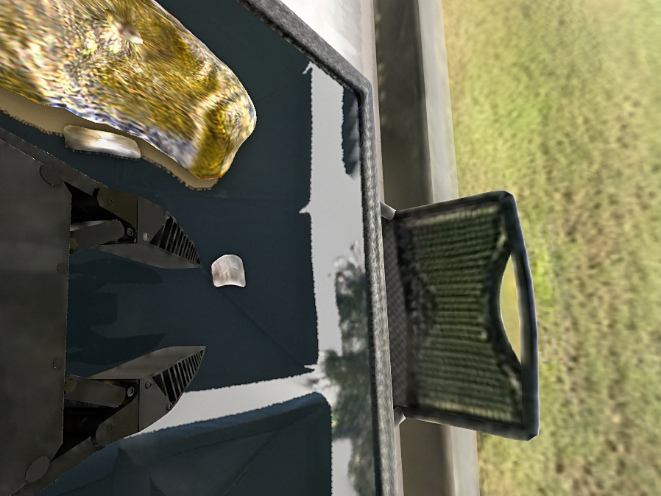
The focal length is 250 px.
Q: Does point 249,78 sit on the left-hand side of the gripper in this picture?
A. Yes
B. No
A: B. No
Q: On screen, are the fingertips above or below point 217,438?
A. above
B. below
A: A. above
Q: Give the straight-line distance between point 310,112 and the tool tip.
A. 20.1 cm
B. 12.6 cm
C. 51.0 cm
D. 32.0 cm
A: D. 32.0 cm
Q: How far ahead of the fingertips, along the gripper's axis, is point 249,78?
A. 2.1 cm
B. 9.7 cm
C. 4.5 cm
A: B. 9.7 cm
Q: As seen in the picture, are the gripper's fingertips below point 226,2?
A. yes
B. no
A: A. yes
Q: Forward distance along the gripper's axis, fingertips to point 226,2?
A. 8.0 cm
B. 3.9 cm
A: A. 8.0 cm
